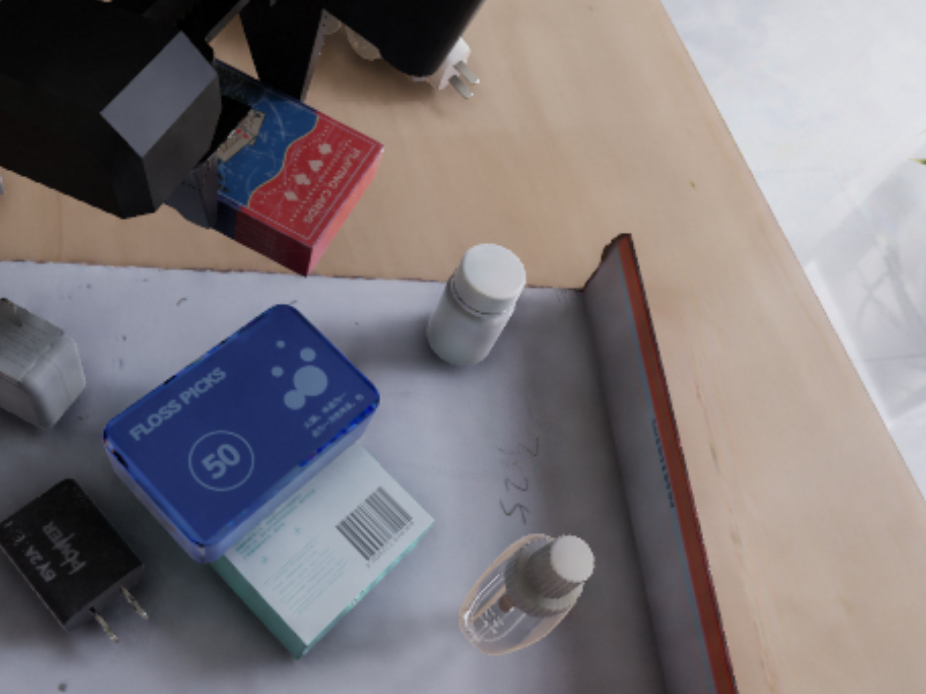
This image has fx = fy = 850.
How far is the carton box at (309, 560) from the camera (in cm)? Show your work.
Real span ~ 7.3 cm
Opposite edges: (254, 611), (395, 482)
Span in pixels = sqrt((395 - 254)**2 + (611 - 482)**2) = 191 px
Distance from the camera = focal length * real span / span in pixels = 850 * 7.3 / 191 = 32.5 cm
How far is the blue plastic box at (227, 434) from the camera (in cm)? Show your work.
Real span ~ 9.2 cm
Opposite edges: (144, 506), (334, 345)
Span in pixels = sqrt((334 - 144)**2 + (506 - 345)**2) = 249 px
Distance from the camera = focal length * real span / span in pixels = 850 * 9.2 / 249 = 31.4 cm
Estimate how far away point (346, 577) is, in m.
0.317
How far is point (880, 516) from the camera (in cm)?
41.6
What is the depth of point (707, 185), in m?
0.502
